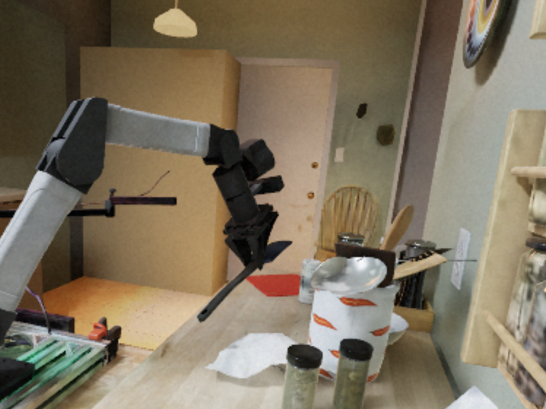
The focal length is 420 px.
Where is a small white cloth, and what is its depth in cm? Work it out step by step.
Location: (253, 360)
Edges: (212, 369), (291, 339)
Size in pixels = √((291 − 212)² + (369 − 339)²) = 85 px
True size ≈ 15.1 cm
Distance from the camera = focal length × true size / size in pixels = 420 × 15.1 / 85 = 74.6 cm
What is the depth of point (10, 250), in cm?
57.2
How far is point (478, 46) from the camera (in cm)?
79.2
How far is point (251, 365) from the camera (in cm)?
68.4
